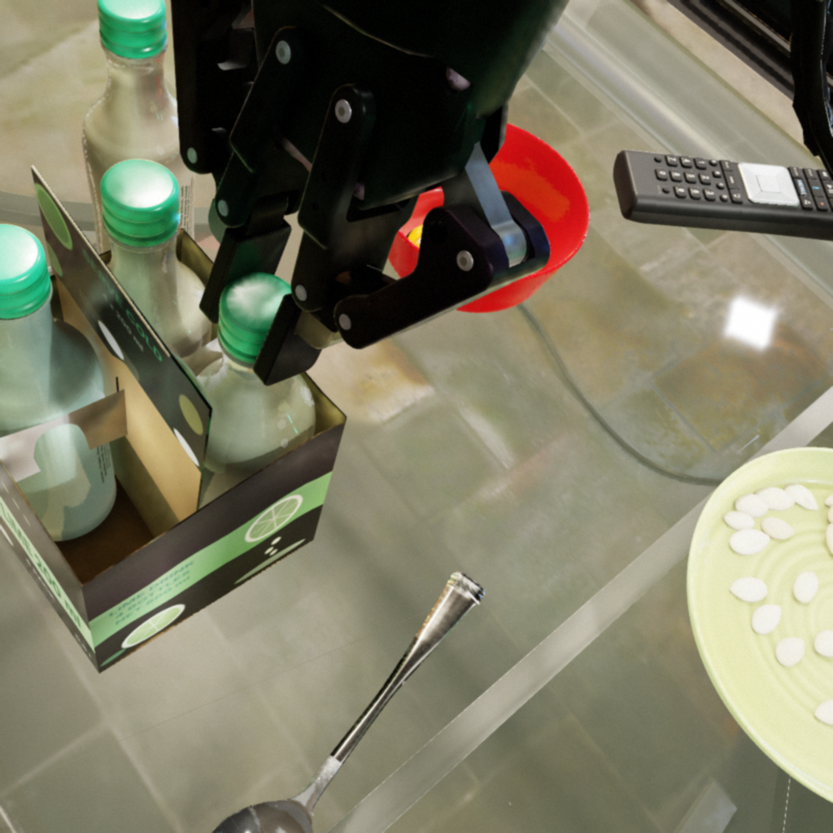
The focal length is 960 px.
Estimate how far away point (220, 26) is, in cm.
26.7
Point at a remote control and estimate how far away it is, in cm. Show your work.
Position in the image: (756, 187)
Edges: (720, 230), (727, 160)
Size in pixels = sqrt((727 - 720)^2 + (230 - 160)^2) = 70 px
Real size ≈ 4.5 cm
Depth = focal length * real size / size in pixels = 960 * 4.5 / 70 = 61.7 cm
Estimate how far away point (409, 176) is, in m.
0.24
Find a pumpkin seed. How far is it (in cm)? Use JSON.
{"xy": [752, 539], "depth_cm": 48.4}
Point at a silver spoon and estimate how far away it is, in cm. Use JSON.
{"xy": [441, 615], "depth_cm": 43.2}
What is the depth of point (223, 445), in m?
0.34
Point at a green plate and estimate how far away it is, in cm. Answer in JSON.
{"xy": [758, 686], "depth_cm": 44.5}
